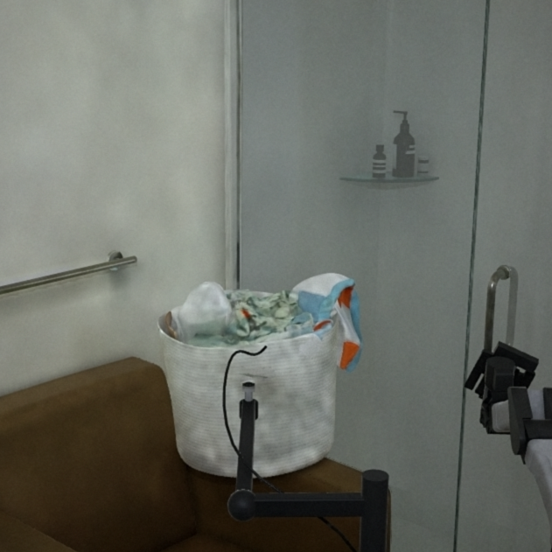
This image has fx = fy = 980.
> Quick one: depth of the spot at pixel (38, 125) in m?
approximately 2.20 metres
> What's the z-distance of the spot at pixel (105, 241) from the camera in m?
approximately 2.41 metres
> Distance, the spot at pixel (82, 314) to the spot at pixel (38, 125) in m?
approximately 0.48 metres
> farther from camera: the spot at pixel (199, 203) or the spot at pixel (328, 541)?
the spot at pixel (199, 203)
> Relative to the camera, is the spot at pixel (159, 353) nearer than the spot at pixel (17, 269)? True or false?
false
